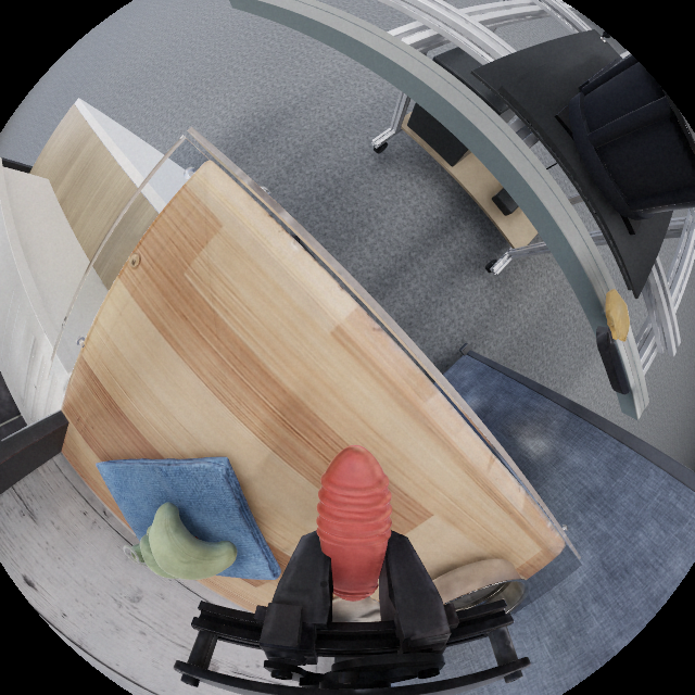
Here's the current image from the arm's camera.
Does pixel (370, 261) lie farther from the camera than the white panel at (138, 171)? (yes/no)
yes
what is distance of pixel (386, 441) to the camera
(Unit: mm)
130 millimeters
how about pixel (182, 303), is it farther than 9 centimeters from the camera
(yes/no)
yes
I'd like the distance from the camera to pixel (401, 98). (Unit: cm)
42 centimeters
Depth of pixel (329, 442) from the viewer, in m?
0.13 meters
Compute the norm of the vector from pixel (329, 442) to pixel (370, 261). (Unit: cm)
62 centimeters
